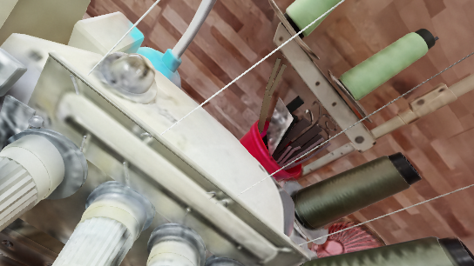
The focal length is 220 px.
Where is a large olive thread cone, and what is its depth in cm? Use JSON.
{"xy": [350, 197], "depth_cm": 32.3}
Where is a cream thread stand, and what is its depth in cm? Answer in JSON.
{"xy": [310, 76], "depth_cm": 34.3}
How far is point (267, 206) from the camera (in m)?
0.15
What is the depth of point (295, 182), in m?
0.43
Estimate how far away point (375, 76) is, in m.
0.32
